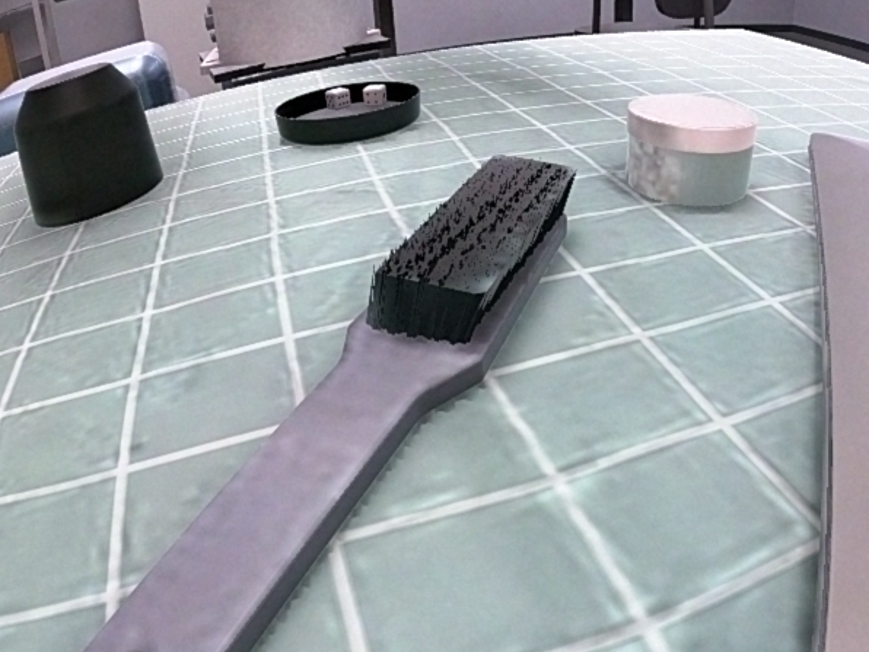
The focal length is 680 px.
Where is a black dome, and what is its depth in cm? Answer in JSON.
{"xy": [83, 108], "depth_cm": 25.2}
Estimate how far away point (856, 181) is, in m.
0.238
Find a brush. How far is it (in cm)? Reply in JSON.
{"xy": [201, 591], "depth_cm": 10.5}
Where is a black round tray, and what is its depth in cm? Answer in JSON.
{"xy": [305, 111], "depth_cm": 37.7}
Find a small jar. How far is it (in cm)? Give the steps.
Pixel: (642, 174)
Edge pixels: (627, 166), (749, 177)
Size in pixels = √((749 - 627)² + (177 - 166)²) = 122 px
Physical size ≈ 4.9 cm
Depth = focal length · physical size / size in pixels = 680 · 4.9 / 122 = 27.3 cm
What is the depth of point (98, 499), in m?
0.133
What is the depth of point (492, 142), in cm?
32.0
